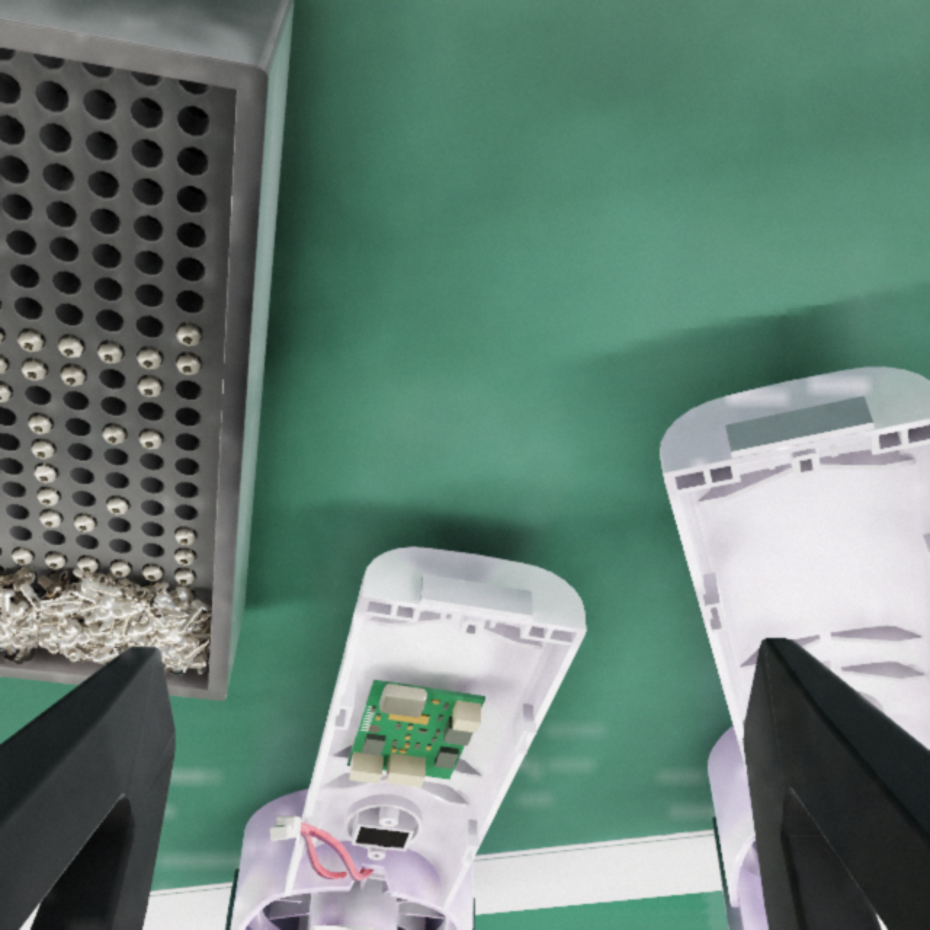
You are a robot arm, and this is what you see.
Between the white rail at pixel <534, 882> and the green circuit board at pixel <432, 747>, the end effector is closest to the green circuit board.
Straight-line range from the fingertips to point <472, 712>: eleven centimetres.
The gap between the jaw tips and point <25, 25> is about nine centimetres.
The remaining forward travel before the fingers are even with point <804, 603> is eight centimetres.
